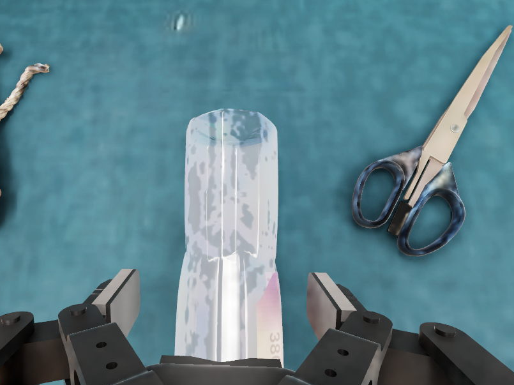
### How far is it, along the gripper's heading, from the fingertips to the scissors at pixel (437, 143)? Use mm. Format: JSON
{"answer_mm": 77}

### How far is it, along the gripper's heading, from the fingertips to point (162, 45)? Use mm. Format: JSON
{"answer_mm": 113}

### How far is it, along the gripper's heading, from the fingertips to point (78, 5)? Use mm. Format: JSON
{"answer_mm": 127}

